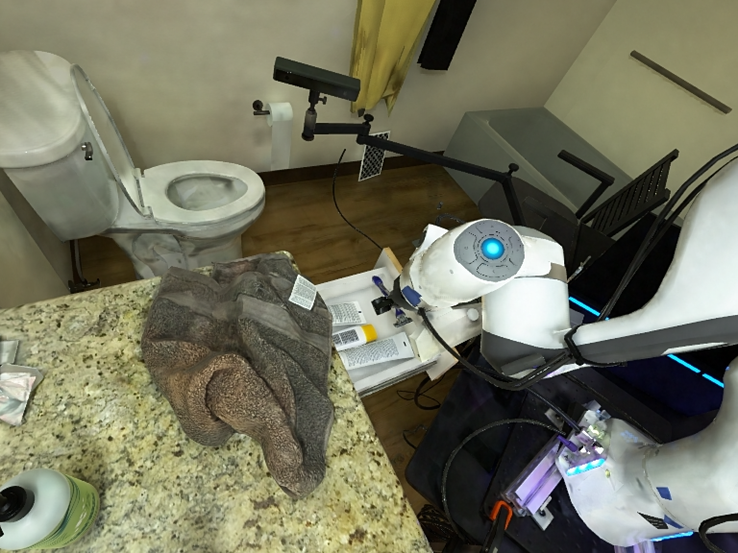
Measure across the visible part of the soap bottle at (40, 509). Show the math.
Actual size ~ 8.3 cm
Opposite edges: (39, 468), (42, 548)
Size in pixels = sqrt((42 - 39)**2 + (548 - 468)**2) = 80 px
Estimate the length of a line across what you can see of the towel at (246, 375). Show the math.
Actual size ~ 26.1 cm
Opposite edges: (151, 377), (327, 375)
Size in pixels = sqrt((327 - 151)**2 + (377 - 375)**2) = 176 px
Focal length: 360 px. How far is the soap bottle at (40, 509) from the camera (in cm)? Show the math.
Depth = focal length * actual size / size in pixels = 360 * 8.3 / 80 = 37.4 cm
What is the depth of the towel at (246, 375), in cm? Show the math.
Depth = focal length * actual size / size in pixels = 360 * 26.1 / 176 = 53.4 cm
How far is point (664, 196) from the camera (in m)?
1.136
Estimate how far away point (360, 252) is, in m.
1.926
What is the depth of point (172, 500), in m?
0.462
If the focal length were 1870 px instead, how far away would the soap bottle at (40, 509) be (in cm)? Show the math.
Depth = focal length * actual size / size in pixels = 1870 * 8.3 / 80 = 194.0 cm
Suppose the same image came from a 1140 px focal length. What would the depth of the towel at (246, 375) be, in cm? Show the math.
Depth = focal length * actual size / size in pixels = 1140 * 26.1 / 176 = 169.1 cm
